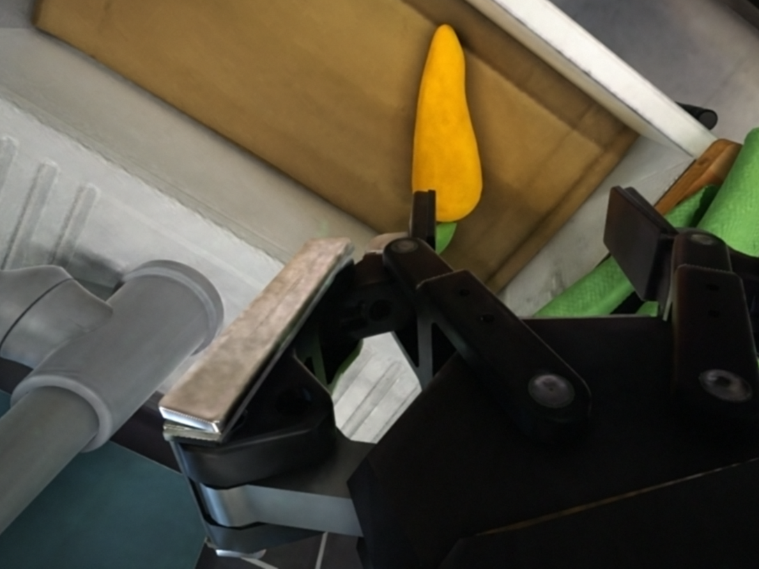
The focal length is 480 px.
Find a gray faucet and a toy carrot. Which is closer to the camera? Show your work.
Gray faucet: at (31, 453), depth ~ 14.1 cm
Toy carrot: at (438, 95), depth ~ 25.4 cm
Depths: 14.1 < 25.4
Answer: gray faucet
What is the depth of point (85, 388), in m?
0.16
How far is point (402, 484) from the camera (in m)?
0.07
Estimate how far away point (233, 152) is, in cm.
30.2
